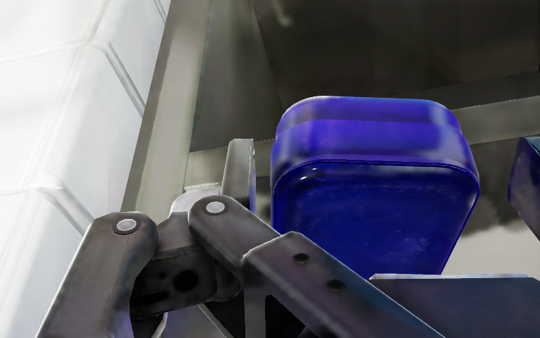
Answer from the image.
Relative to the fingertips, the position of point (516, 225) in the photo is lower.
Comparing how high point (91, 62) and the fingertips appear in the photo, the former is higher.
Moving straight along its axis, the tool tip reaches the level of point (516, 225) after 3.4 centimeters.
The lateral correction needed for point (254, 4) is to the left.
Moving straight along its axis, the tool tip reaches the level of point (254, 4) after 28.4 centimeters.
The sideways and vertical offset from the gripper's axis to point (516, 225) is 7.0 centimeters to the right and 5.1 centimeters down.
